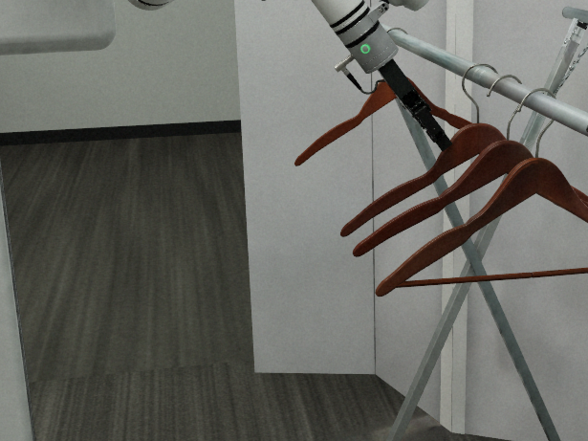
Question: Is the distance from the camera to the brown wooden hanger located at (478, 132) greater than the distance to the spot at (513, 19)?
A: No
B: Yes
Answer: A

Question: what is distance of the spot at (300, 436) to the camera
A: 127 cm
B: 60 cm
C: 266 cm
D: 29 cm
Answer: C

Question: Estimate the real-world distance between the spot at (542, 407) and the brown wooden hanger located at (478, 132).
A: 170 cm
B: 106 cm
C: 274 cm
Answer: B

